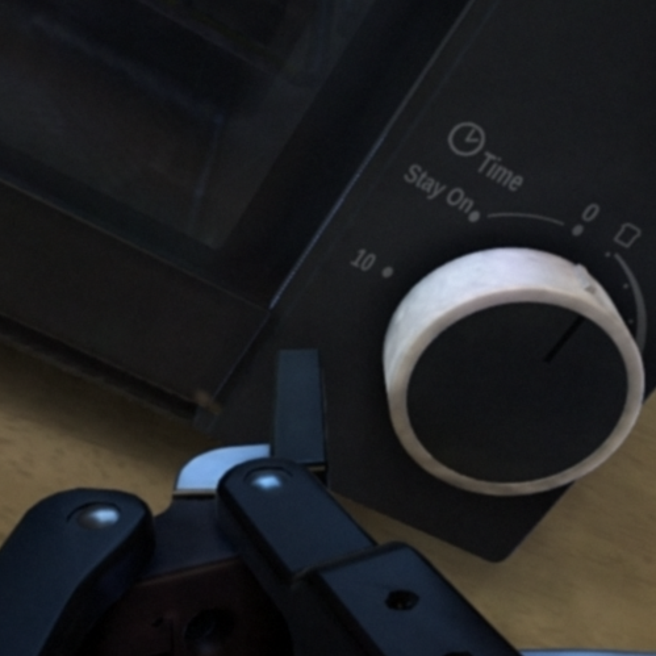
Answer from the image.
TCP to the spot at pixel (x=521, y=610), side/vertical/depth components?
right 1.8 centimeters, then down 8.0 centimeters, then forward 5.1 centimeters

